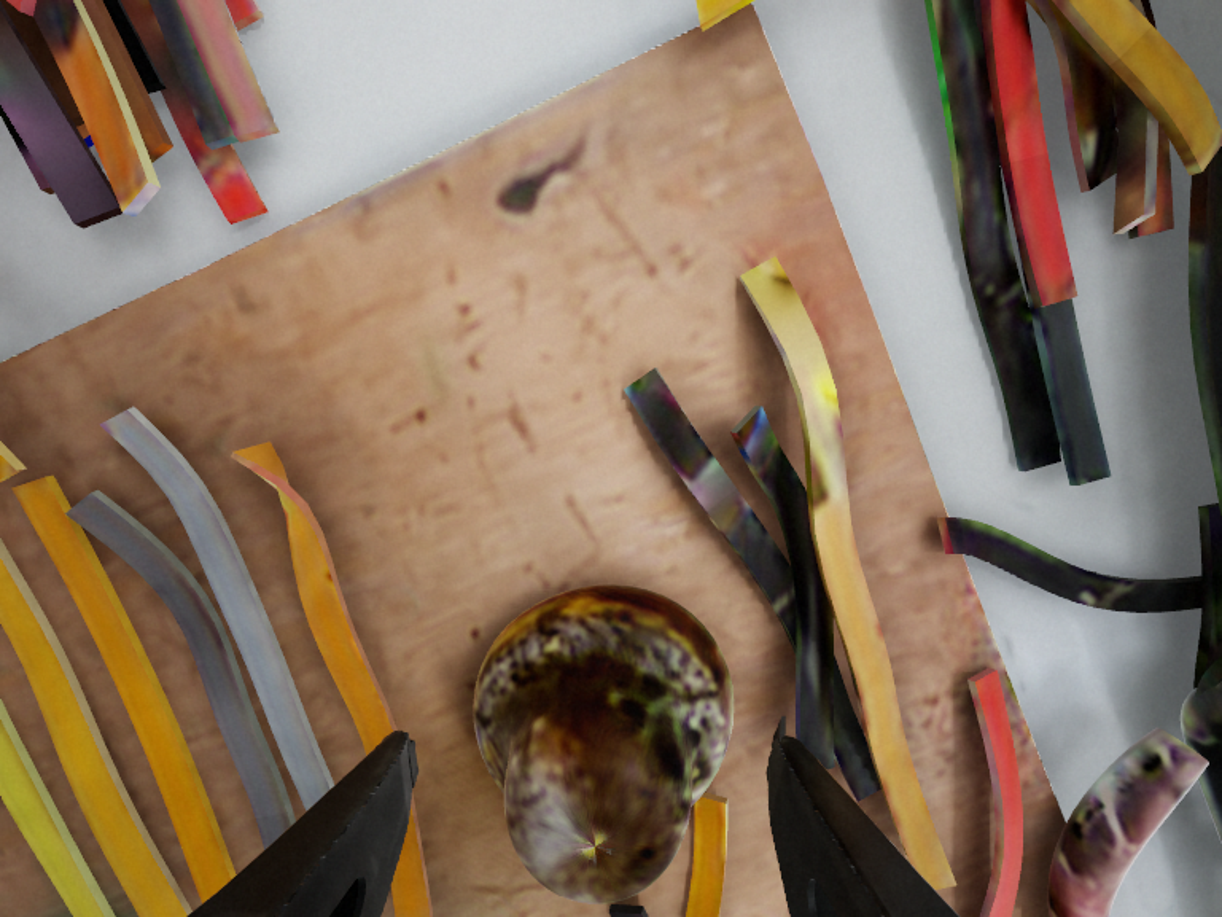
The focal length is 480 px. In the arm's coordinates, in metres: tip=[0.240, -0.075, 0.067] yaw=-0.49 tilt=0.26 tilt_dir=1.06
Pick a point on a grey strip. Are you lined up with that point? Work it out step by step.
Grey strip: pixel (94, 505)
Where the gripper would land: (598, 660)
Gap right in the picture ~ -0.117 m
Gap up in the picture ~ 0.037 m
Picture right, in the arm's axes = (cos(yaw), sin(yaw)) = (cos(-0.49), sin(-0.49)) = (0.882, -0.471)
Picture up, in the arm's axes = (-sin(yaw), cos(yaw)) = (0.471, 0.882)
Move = gap right * picture right + gap up * picture up = -0.117 * (0.882, -0.471) + 0.037 * (0.471, 0.882) = (-0.086, 0.088) m
Target = tip + move = (0.240, -0.075) + (-0.086, 0.088) = (0.154, 0.013) m
Length of the move = sqrt((-0.086)**2 + 0.088**2) = 0.123 m
Lined up (within 0.02 m)? 0.123 >= 0.02, so no
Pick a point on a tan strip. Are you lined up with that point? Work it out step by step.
Tan strip: pixel (901, 798)
Where the gripper would land: (598, 660)
Gap right in the picture ~ 0.076 m
Gap up in the picture ~ -0.028 m
Picture right, in the arm's axes = (cos(yaw), sin(yaw)) = (cos(-0.49), sin(-0.49)) = (0.882, -0.471)
Picture up, in the arm's axes = (-sin(yaw), cos(yaw)) = (0.471, 0.882)
Move = gap right * picture right + gap up * picture up = 0.076 * (0.882, -0.471) + (-0.028) * (0.471, 0.882) = (0.054, -0.060) m
Target = tip + move = (0.240, -0.075) + (0.054, -0.060) = (0.294, -0.135) m
Length of the move = sqrt(0.054**2 + (-0.060)**2) = 0.081 m
Lined up (within 0.02 m)? 0.081 >= 0.02, so no
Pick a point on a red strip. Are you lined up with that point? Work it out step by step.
Red strip: pixel (1006, 64)
Where the gripper would land: (598, 660)
Gap right in the picture ~ 0.084 m
Gap up in the picture ~ 0.142 m
Picture right, in the arm's axes = (cos(yaw), sin(yaw)) = (cos(-0.49), sin(-0.49)) = (0.882, -0.471)
Picture up, in the arm's axes = (-sin(yaw), cos(yaw)) = (0.471, 0.882)
Move = gap right * picture right + gap up * picture up = 0.084 * (0.882, -0.471) + 0.142 * (0.471, 0.882) = (0.141, 0.086) m
Target = tip + move = (0.240, -0.075) + (0.141, 0.086) = (0.381, 0.011) m
Length of the move = sqrt(0.141**2 + 0.086**2) = 0.165 m
Lined up (within 0.02 m)? 0.165 >= 0.02, so no
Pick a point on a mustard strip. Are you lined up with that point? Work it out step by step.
Mustard strip: pixel (1194, 140)
Where the gripper would land: (598, 660)
Gap right in the picture ~ 0.118 m
Gap up in the picture ~ 0.124 m
Picture right, in the arm's axes = (cos(yaw), sin(yaw)) = (cos(-0.49), sin(-0.49)) = (0.882, -0.471)
Picture up, in the arm's axes = (-sin(yaw), cos(yaw)) = (0.471, 0.882)
Move = gap right * picture right + gap up * picture up = 0.118 * (0.882, -0.471) + 0.124 * (0.471, 0.882) = (0.162, 0.054) m
Target = tip + move = (0.240, -0.075) + (0.162, 0.054) = (0.402, -0.021) m
Length of the move = sqrt(0.162**2 + 0.054**2) = 0.171 m
Lined up (within 0.02 m)? 0.171 >= 0.02, so no
